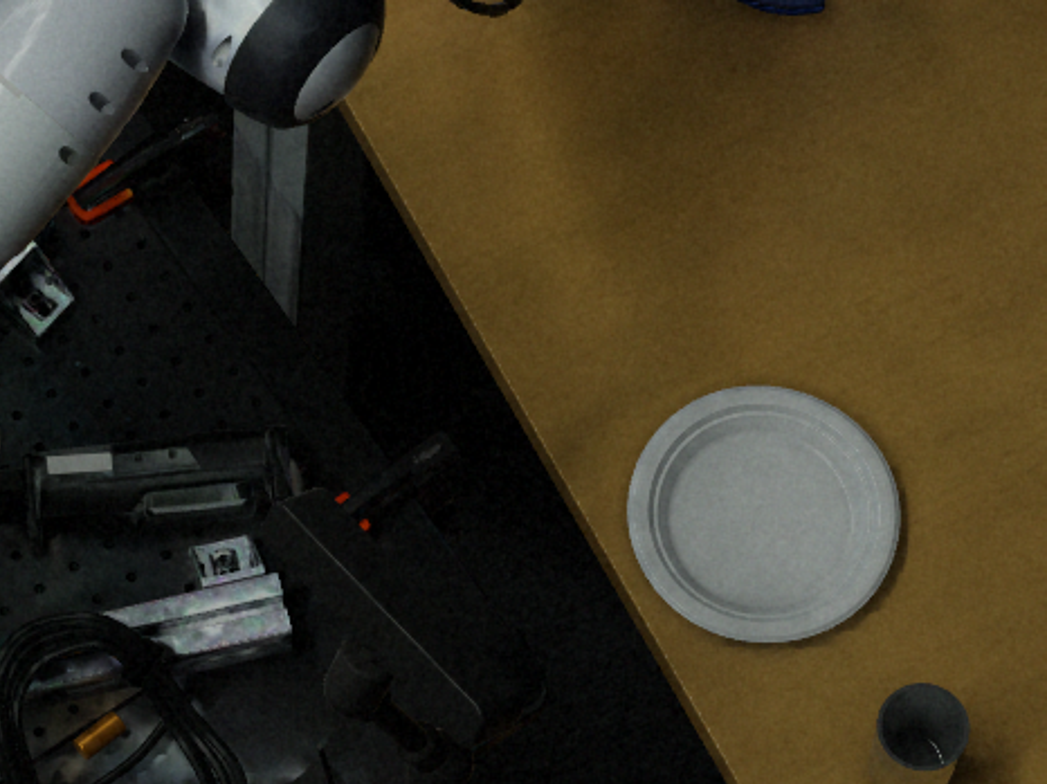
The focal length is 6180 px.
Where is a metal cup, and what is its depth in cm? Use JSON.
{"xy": [911, 771], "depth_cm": 384.0}
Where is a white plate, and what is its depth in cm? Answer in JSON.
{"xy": [818, 504], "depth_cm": 397.3}
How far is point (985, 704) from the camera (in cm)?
393.3
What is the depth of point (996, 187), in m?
4.046
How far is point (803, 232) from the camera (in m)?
4.035
